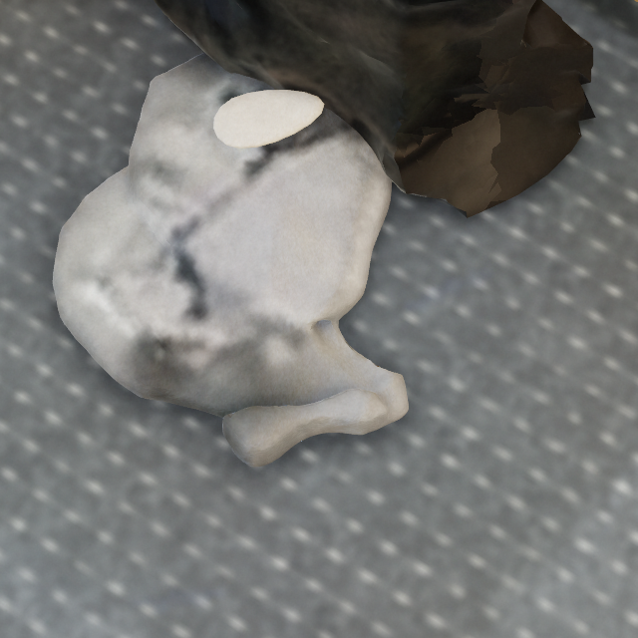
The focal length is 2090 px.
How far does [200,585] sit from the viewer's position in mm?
1319

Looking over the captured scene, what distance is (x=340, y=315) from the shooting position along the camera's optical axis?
4.452 feet

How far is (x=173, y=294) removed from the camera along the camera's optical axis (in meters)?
1.35

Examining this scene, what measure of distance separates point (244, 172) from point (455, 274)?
0.536 ft

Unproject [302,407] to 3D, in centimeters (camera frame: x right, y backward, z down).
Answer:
(-1.0, -131.8, 5.6)

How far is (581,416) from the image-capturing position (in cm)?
137.3

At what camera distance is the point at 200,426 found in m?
1.36

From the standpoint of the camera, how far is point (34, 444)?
1.35m

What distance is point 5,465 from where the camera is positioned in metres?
1.35

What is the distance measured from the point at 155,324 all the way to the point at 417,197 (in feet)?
0.71

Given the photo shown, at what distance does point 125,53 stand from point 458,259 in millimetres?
281

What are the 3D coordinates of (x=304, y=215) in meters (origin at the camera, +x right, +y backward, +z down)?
(-0.009, -1.355, -0.067)

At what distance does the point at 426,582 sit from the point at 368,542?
1.77 inches

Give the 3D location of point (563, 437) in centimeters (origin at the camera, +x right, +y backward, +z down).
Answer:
(16.0, -136.7, 7.7)

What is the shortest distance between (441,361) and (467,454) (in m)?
0.07

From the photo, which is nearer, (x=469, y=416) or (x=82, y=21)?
(x=469, y=416)

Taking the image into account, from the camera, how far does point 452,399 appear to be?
137.5 cm

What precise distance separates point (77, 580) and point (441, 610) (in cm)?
23.1

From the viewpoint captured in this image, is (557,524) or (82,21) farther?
(82,21)

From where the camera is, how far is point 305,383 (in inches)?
52.61
